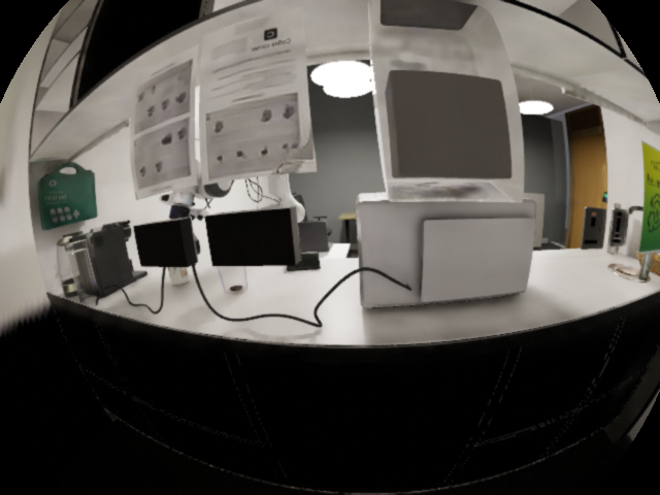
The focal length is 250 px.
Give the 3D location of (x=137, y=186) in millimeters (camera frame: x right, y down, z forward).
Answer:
(-415, -132, 412)

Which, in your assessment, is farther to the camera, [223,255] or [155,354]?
[155,354]

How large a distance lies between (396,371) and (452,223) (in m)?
0.31

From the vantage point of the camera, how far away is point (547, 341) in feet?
1.20

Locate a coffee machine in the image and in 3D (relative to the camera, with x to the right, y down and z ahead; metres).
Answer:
(111,264), at (-0.822, 0.064, 0.678)

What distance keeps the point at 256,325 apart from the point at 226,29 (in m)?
0.61

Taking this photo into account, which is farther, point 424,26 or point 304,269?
point 304,269

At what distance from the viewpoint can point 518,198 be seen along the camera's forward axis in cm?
33.1

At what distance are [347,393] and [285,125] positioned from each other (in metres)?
0.51

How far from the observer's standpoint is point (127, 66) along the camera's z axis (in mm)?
346

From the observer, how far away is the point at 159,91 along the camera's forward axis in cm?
35.0

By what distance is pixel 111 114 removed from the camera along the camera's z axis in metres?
0.55

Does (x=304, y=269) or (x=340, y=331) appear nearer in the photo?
(x=340, y=331)

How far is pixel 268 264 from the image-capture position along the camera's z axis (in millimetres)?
367

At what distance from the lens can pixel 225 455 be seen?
2.047 ft

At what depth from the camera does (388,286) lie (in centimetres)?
52.6

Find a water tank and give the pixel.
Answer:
[83,268]

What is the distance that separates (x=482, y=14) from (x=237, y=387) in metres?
0.95

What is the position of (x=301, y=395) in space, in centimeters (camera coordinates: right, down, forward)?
(-6.1, 32.1, 47.0)
